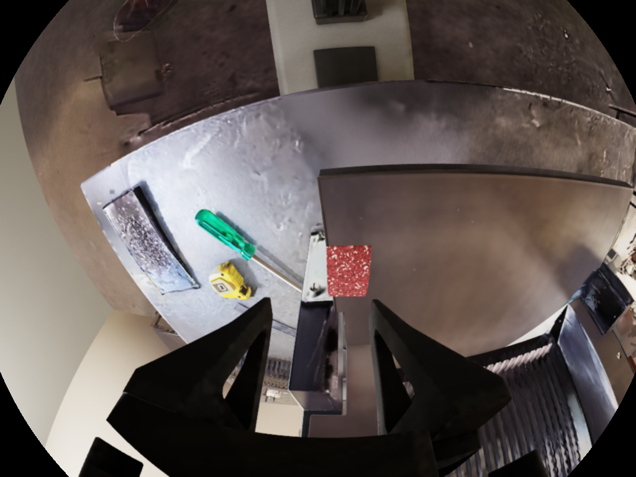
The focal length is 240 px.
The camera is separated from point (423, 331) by 187 mm.
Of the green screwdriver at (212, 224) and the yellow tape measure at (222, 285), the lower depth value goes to the green screwdriver.
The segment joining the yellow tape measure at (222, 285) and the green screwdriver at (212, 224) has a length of 103 mm.
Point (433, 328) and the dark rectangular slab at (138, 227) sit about 422 mm from each other.
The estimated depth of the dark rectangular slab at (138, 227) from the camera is 306 mm.
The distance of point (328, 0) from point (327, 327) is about 647 mm.
